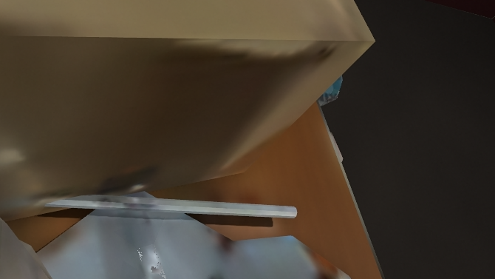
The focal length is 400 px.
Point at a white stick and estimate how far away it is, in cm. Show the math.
Location: (241, 210)
Edges: (59, 200), (296, 211)
Span in the image = √((296 - 59)² + (211 - 200)²) = 237 px
Real span ≈ 13.2 cm
Depth = focal length · real span / span in the image = 400 · 13.2 / 237 = 22.3 cm
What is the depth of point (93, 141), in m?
0.154
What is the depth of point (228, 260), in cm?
21.8
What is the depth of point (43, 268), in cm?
10.7
